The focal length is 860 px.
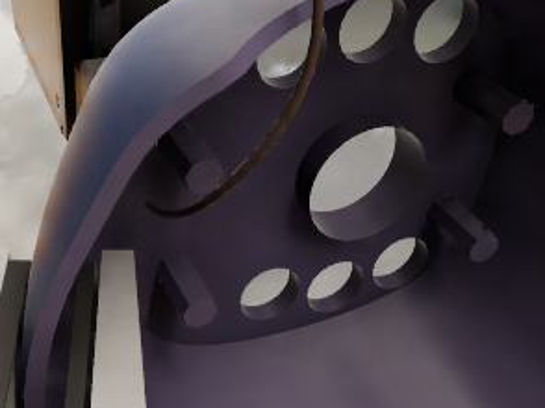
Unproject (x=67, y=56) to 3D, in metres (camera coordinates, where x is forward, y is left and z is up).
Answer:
(0.230, 0.056, 0.040)

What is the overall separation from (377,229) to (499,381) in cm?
3.5

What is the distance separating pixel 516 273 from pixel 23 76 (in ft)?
0.95

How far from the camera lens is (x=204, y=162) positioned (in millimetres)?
113

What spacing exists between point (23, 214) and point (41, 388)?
23.3 centimetres

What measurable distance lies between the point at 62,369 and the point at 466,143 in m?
0.08

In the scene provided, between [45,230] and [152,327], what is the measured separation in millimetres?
54

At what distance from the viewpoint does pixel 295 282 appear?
0.500 feet

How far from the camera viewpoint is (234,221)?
5.39 inches

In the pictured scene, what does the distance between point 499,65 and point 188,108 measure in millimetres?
79

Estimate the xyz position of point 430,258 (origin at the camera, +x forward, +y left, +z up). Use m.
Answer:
(0.163, -0.029, -0.010)

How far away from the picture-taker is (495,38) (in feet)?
0.46

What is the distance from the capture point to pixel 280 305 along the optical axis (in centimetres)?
15.4

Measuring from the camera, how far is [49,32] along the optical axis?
9.49 inches

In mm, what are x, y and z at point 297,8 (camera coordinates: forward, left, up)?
(88, -2, 20)

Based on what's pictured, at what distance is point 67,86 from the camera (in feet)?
0.77

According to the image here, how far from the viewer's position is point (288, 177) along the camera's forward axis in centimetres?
13.7

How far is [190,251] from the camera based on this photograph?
136mm
